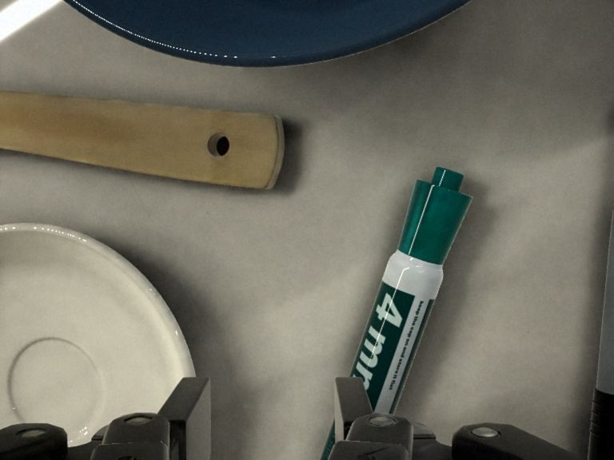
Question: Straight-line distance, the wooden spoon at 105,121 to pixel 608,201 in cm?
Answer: It comes to 16.4 cm.

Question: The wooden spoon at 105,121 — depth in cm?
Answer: I'd estimate 23.4 cm.

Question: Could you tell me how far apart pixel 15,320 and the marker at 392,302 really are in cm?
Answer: The distance is about 13.8 cm.

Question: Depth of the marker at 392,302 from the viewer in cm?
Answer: It's about 20.7 cm away.

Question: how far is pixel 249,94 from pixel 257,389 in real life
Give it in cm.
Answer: Straight line: 10.1 cm.

